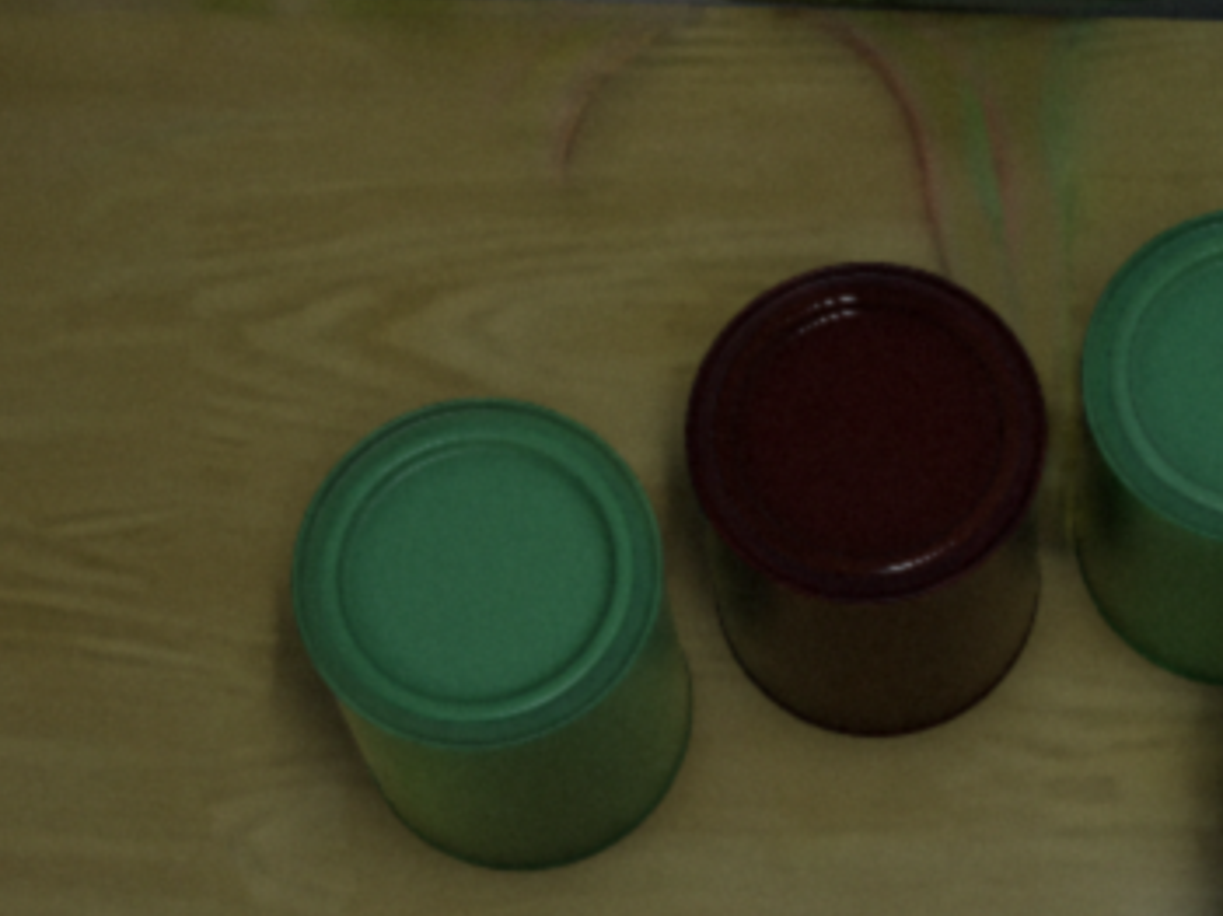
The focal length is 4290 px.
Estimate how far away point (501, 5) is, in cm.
141.3
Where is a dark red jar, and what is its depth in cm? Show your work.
Location: (987, 613)
Endpoints: (699, 499), (1041, 499)
Size in pixels = 1041 - 699 = 342 px
Physical size ≈ 9.6 cm
Distance = focal length · physical size / size in pixels = 4290 · 9.6 / 342 = 120.4 cm
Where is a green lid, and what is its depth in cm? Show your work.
Location: (508, 589)
Endpoints: (317, 573), (635, 573)
Size in pixels = 635 - 317 = 318 px
Physical size ≈ 8.8 cm
Distance = focal length · physical size / size in pixels = 4290 · 8.8 / 318 = 118.7 cm
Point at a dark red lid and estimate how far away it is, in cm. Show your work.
Location: (854, 456)
Endpoints: (713, 430), (1022, 430)
Size in pixels = 1022 - 713 = 309 px
Physical size ≈ 8.7 cm
Distance = focal length · physical size / size in pixels = 4290 · 8.7 / 309 = 120.8 cm
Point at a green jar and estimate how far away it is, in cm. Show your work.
Location: (630, 739)
Endpoints: (318, 673), (670, 597)
Size in pixels = √((670 - 318)² + (673 - 597)²) = 360 px
Physical size ≈ 9.9 cm
Distance = focal length · physical size / size in pixels = 4290 · 9.9 / 360 = 118.0 cm
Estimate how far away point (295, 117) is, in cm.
139.6
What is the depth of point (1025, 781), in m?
1.324
